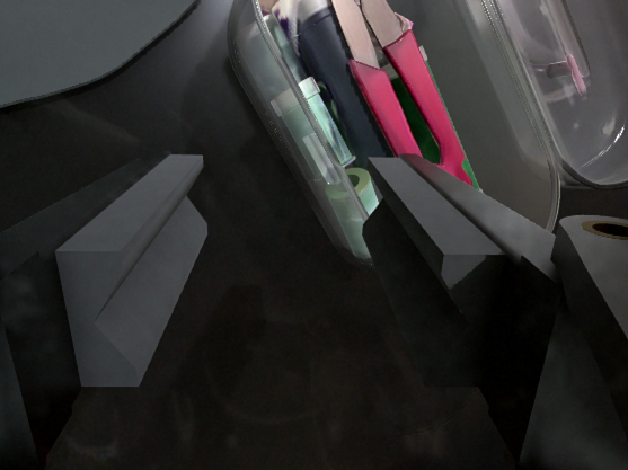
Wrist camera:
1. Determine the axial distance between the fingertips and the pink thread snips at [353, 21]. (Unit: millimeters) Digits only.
54
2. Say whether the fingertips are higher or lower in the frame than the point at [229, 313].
higher
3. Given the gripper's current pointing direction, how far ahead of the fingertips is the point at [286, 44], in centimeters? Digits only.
6.6
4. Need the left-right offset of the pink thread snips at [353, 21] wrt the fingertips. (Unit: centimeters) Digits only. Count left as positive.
-2.1
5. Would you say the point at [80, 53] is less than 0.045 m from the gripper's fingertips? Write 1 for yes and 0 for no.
0
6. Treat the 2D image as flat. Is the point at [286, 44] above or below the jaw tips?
above
